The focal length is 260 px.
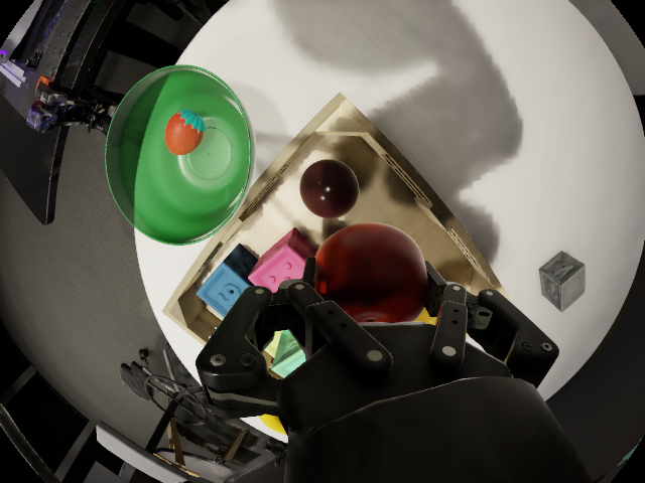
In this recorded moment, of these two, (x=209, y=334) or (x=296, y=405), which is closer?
(x=296, y=405)

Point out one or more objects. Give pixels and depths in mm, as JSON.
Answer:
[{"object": "green bowl", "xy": [141, 154], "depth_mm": 212}, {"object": "dark plum", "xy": [334, 197], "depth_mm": 208}, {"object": "strawberry", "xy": [185, 127], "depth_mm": 204}, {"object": "gray cube", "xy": [566, 276], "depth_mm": 235}]

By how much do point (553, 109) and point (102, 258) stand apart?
1903mm

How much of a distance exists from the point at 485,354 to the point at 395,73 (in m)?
0.26

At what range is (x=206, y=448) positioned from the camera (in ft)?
4.17

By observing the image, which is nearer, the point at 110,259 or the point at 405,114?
the point at 405,114

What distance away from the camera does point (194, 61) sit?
21.6 cm

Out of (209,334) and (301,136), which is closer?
(301,136)

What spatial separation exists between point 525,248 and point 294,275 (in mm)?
299

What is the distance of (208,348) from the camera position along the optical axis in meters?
0.08

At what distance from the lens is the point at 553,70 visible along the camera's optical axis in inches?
7.40

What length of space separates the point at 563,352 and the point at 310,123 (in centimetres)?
63.4

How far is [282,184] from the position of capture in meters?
0.26

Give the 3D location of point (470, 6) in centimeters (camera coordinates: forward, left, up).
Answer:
(17.6, -17.2, 27.4)

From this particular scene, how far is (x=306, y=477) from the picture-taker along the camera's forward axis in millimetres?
35

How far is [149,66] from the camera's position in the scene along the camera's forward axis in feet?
2.68

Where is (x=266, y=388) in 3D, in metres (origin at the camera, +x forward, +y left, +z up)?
(0.073, 0.018, -0.048)

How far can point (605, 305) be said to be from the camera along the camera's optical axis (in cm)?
30.2
